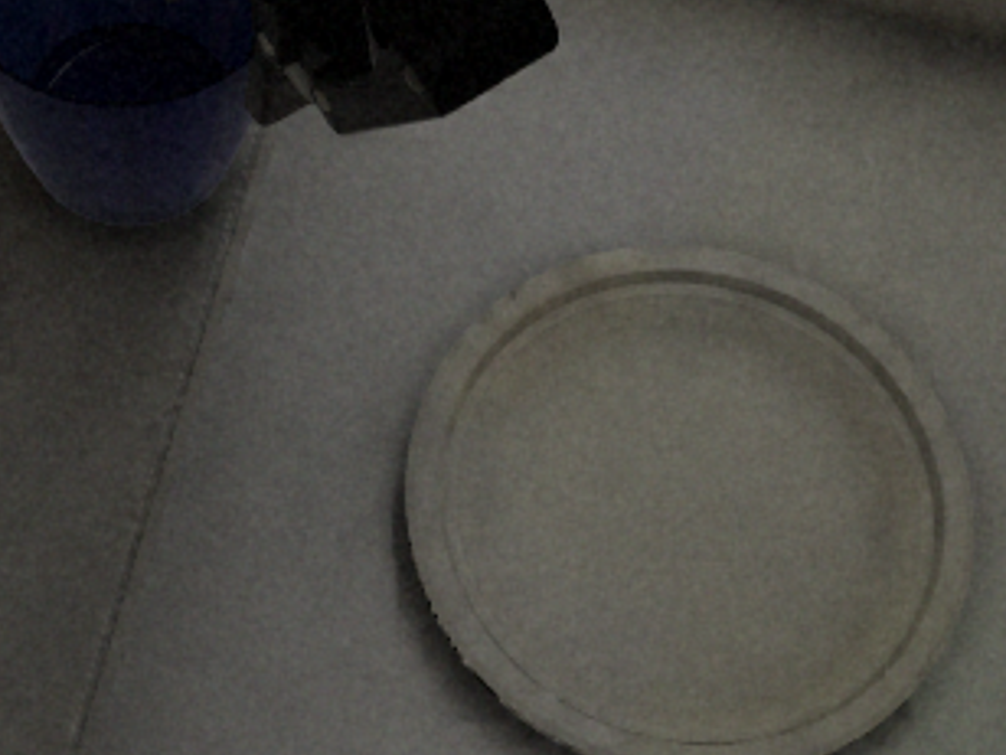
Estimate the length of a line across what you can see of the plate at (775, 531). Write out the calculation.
Physical size ≈ 17.6 cm
Opposite edges: (405, 513), (973, 513)
Size in the image = 973 − 405 = 568 px
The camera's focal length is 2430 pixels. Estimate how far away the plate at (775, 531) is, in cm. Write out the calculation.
Depth = focal length × physical size / size in the image = 2430 × 17.6 / 568 = 75.3 cm
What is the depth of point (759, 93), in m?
0.840
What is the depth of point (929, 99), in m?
0.849
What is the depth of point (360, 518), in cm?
74.6
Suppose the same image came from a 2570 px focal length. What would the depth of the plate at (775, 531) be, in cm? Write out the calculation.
Depth = focal length × physical size / size in the image = 2570 × 17.6 / 568 = 79.6 cm
